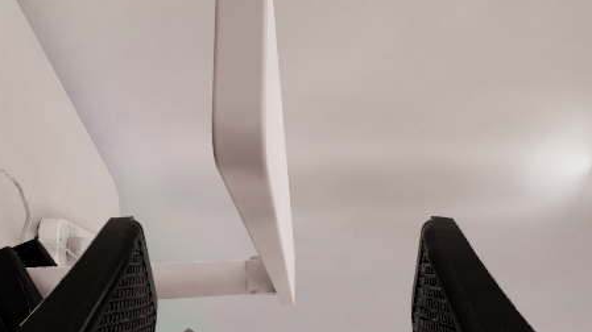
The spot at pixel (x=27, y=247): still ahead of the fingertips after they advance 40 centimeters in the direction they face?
no
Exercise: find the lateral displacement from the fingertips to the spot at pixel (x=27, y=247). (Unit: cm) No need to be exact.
The left-right offset of the spot at pixel (x=27, y=247) with respect to the end effector is 19 centimeters to the left.
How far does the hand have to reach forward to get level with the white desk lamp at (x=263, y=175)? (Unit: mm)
The white desk lamp at (x=263, y=175) lies ahead of the gripper tips, along the gripper axis, by 6 millimeters.
